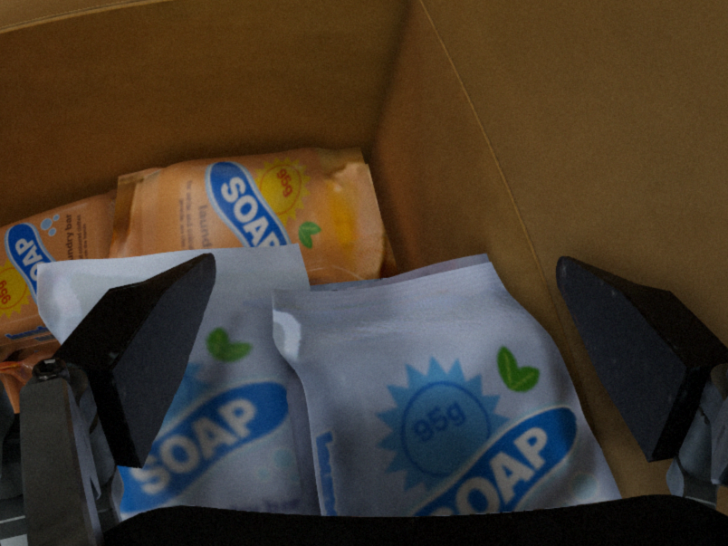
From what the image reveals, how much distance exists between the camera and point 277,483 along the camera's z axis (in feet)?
0.442

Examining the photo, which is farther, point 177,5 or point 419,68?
point 419,68

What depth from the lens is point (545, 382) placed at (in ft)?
0.435

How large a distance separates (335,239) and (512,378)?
151 millimetres

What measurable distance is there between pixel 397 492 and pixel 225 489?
0.172 feet

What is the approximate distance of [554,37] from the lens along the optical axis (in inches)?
4.92

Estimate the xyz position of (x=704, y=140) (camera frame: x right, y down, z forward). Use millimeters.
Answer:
(70, -26, 90)

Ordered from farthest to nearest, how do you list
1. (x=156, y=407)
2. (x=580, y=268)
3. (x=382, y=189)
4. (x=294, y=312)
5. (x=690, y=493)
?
(x=382, y=189)
(x=294, y=312)
(x=580, y=268)
(x=156, y=407)
(x=690, y=493)

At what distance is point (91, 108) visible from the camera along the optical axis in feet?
0.692

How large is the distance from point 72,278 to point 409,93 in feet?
0.512

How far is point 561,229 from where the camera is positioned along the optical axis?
0.134 m

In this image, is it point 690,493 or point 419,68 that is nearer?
point 690,493

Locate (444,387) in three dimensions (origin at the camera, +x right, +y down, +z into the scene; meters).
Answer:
(0.019, 0.028, 0.123)

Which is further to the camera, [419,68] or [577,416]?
[419,68]

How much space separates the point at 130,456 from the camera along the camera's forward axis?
7.7 cm

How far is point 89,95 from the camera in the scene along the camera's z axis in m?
0.203

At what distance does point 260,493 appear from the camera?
13.3cm

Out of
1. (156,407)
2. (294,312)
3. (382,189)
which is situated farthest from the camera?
(382,189)

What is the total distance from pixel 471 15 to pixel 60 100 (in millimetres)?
177

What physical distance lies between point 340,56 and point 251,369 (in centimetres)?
14.7

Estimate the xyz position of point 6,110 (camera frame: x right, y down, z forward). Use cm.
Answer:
(-16.2, -7.2, 19.3)

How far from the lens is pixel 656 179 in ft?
0.339

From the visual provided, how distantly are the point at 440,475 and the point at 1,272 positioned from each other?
25.9 centimetres
